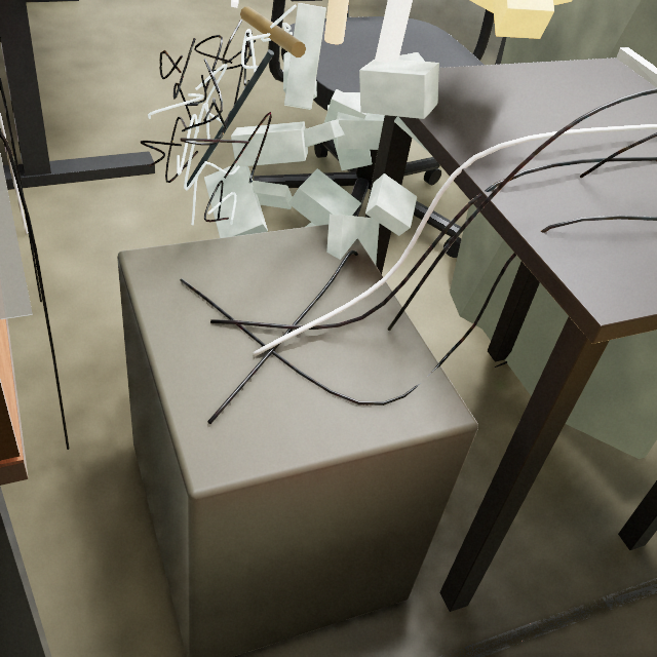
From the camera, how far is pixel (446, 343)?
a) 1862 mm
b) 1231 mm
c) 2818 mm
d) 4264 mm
a
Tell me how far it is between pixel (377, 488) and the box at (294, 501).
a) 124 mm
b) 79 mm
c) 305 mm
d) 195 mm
a
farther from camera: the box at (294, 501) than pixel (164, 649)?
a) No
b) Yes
a
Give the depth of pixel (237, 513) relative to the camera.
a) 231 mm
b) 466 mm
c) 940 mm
c
